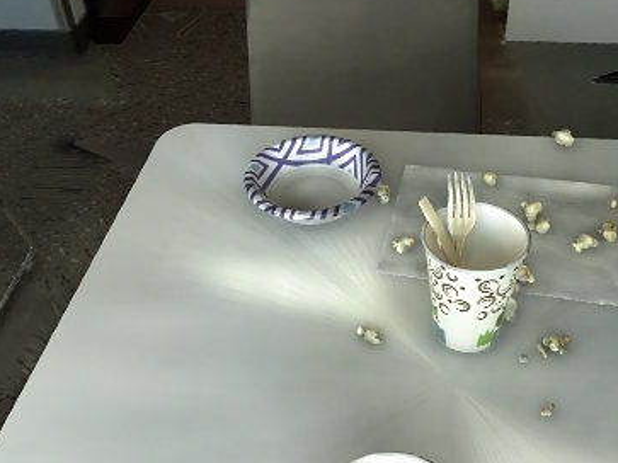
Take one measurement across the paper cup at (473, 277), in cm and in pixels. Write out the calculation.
Physical size: about 7.7 cm
Opposite edges: (429, 284), (519, 271)
Size in pixels = sqrt((519 - 429)^2 + (284 - 271)^2) = 91 px
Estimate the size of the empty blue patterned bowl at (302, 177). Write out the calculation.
Physical size: about 14.9 cm
Opposite edges: (243, 179), (381, 179)
Size in pixels = 381 - 243 = 138 px
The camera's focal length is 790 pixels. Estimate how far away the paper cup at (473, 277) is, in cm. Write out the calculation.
Depth = focal length * physical size / size in pixels = 790 * 7.7 / 91 = 66.8 cm
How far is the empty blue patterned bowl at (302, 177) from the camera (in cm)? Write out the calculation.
Depth = focal length * physical size / size in pixels = 790 * 14.9 / 138 = 85.3 cm
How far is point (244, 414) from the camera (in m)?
0.680
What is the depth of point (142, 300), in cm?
79.2
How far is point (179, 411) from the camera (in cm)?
68.9
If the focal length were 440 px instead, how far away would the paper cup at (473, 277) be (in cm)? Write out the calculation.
Depth = focal length * physical size / size in pixels = 440 * 7.7 / 91 = 37.2 cm
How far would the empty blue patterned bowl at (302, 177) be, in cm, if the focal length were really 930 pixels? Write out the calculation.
Depth = focal length * physical size / size in pixels = 930 * 14.9 / 138 = 100.4 cm
